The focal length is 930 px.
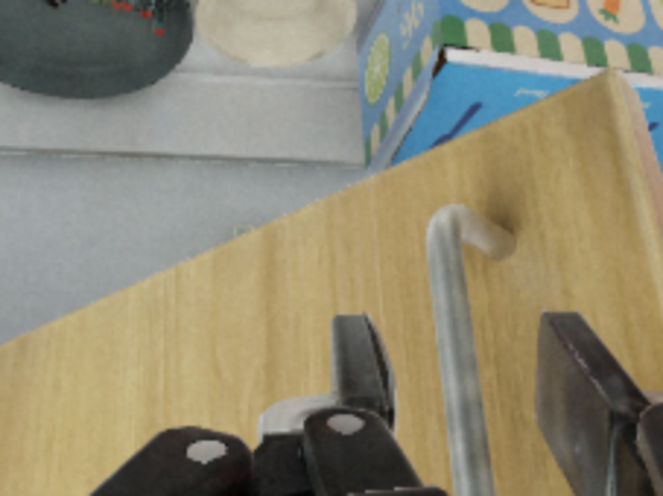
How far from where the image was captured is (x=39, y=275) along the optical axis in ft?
2.992

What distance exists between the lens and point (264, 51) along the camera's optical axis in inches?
37.54

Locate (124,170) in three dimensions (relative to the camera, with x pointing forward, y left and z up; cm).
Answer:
(98.1, 22.1, 8.3)

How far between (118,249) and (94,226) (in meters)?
0.036

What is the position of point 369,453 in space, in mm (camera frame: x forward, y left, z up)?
(116, -4, -25)

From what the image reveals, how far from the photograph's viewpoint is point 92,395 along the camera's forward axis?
12.80 inches

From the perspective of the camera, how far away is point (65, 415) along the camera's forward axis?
1.086ft

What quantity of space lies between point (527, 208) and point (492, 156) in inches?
0.78

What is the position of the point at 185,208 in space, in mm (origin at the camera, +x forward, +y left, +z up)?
(973, 154, 42)

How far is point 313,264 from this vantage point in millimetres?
277

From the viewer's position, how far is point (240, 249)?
0.983 feet

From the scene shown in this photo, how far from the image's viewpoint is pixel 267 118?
3.363ft

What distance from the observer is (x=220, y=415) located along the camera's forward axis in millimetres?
281

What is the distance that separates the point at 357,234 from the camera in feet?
0.882
